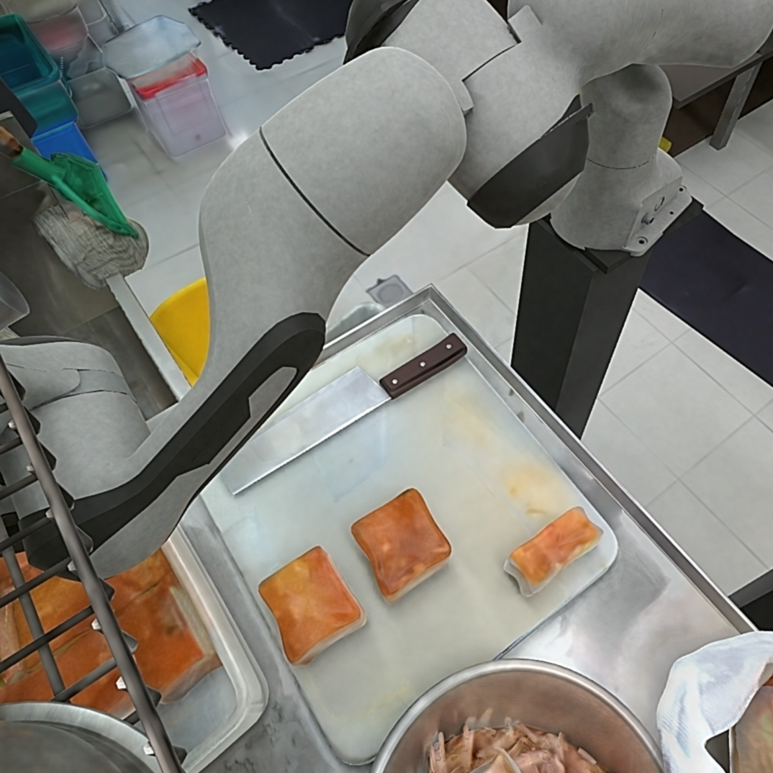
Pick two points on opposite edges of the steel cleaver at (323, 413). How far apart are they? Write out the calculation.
Physical size: about 32.0 cm
Edge pixels: (220, 475), (456, 334)
Size in the image = sqrt((456 - 220)^2 + (475 - 334)^2) = 275 px
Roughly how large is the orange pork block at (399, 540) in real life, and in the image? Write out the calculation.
Physical size: about 8.6 cm
Edge pixels: (379, 507), (423, 581)
Size in the image = sqrt((423 - 379)^2 + (581 - 507)^2) = 86 px
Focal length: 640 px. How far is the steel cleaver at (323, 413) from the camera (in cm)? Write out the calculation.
Depth = focal length * physical size / size in the image = 640 * 32.0 / 275 = 74.5 cm
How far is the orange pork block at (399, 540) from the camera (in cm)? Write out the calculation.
Depth = focal length * physical size / size in the image = 640 * 8.6 / 86 = 64.0 cm
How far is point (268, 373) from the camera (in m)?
0.410
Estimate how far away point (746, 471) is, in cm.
163.4
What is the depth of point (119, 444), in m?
0.442
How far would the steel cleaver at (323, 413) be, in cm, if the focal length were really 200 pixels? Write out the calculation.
Depth = focal length * physical size / size in the image = 200 * 32.0 / 275 = 23.3 cm
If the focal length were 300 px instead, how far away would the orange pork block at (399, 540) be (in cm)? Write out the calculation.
Depth = focal length * physical size / size in the image = 300 * 8.6 / 86 = 30.0 cm
